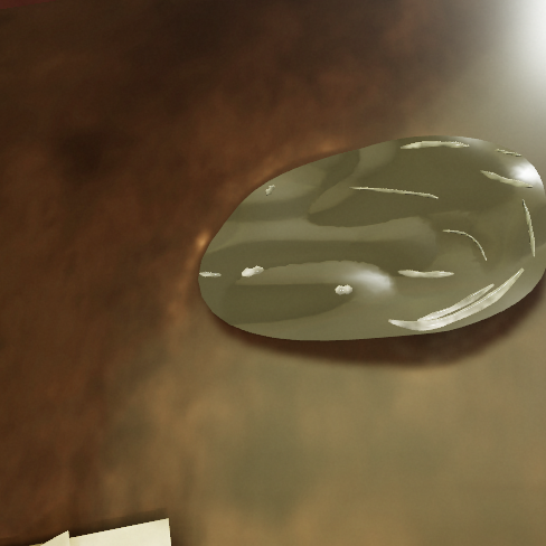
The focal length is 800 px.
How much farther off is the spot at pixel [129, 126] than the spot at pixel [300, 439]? 68 millimetres
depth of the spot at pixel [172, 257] 186 millimetres
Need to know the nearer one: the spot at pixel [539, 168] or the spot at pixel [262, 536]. the spot at pixel [262, 536]
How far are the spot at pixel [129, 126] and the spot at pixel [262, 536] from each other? 122 millimetres
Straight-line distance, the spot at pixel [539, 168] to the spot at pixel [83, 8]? 160 millimetres
